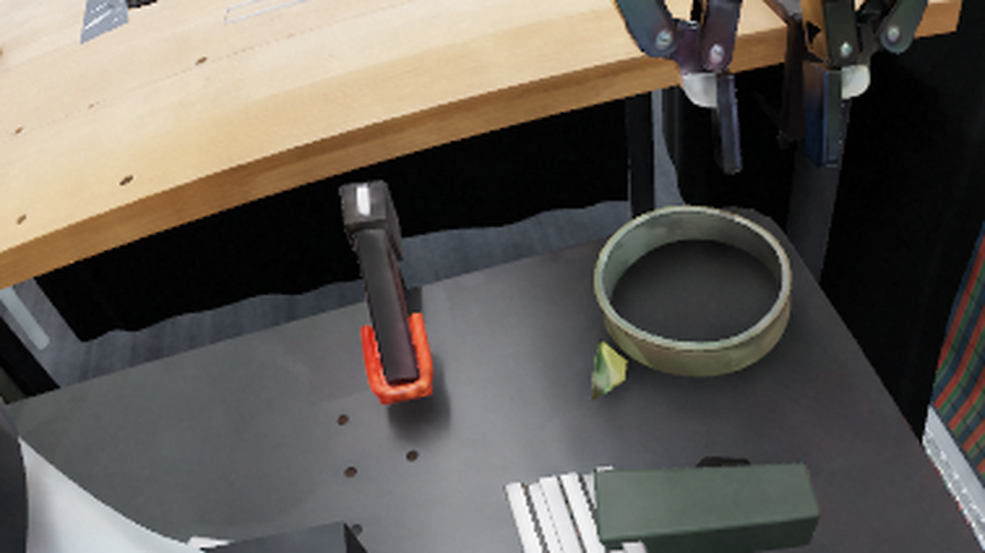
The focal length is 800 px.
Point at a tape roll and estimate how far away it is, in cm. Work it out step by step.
Location: (650, 230)
Edges: (594, 290), (788, 290)
Apparent size = 788 - 594 = 194 px
Physical size: about 7.9 cm
Distance = focal length * physical size / apparent size = 800 * 7.9 / 194 = 32.6 cm
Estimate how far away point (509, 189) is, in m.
1.557
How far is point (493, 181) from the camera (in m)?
1.532
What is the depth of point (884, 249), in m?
0.772
